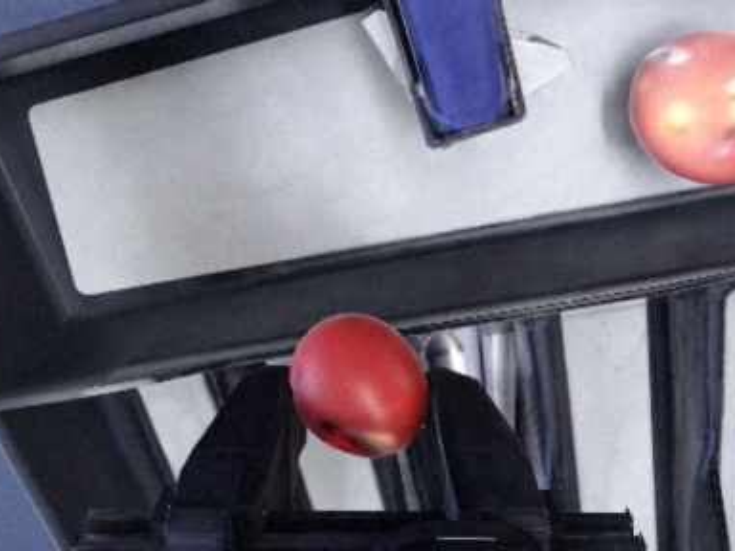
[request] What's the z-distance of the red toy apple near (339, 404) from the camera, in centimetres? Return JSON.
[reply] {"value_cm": 13.9}
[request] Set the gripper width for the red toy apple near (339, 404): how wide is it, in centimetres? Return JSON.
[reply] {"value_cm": 2.9}
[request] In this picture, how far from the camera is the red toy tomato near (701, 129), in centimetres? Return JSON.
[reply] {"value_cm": 18.2}
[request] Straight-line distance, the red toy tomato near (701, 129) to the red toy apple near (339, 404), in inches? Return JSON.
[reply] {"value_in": 4.9}
